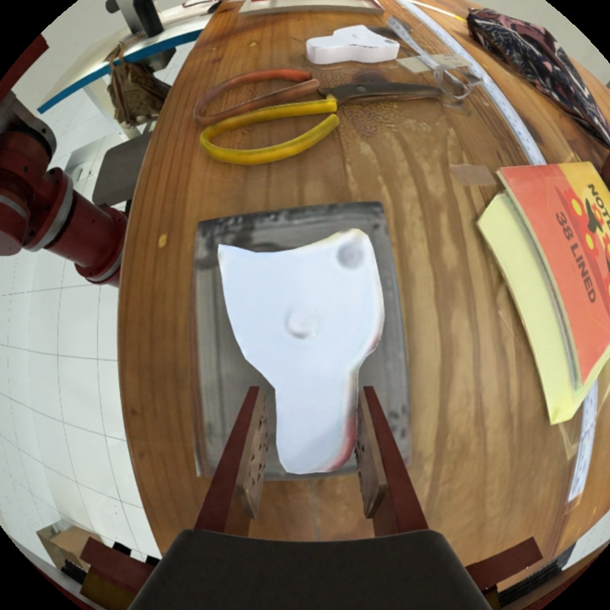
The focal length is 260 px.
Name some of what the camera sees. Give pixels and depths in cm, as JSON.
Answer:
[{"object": "open shallow box", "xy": [356, 8], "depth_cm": 17.8}, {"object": "scissors", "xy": [407, 89], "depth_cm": 14.4}, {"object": "brown bag", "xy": [138, 101], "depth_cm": 61.2}, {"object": "long ruler", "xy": [499, 100], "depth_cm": 15.2}, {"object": "pale yellow paper", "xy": [557, 365], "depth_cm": 11.0}, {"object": "notebook", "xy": [580, 228], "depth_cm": 11.9}]

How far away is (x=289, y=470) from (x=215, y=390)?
5.7 cm

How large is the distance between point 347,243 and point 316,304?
0.080ft

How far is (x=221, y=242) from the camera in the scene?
12.9 cm

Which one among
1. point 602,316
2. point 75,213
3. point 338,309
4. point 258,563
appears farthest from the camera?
point 75,213

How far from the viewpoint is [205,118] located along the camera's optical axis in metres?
0.14

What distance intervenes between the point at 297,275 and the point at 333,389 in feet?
0.13

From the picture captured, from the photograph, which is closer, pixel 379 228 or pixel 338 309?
pixel 338 309

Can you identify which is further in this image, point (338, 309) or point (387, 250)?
point (387, 250)

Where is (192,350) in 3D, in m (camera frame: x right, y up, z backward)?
(-0.055, -0.022, -0.120)

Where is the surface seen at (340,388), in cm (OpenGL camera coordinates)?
(1.1, -2.7, -8.2)

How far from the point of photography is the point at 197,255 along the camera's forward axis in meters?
0.13

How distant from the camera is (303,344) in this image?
0.09m

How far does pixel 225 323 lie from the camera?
12.2 cm

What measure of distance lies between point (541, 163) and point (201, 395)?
30.7 centimetres

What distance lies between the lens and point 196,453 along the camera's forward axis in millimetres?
112

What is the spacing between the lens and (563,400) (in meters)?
0.11

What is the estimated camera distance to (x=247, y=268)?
0.09 m
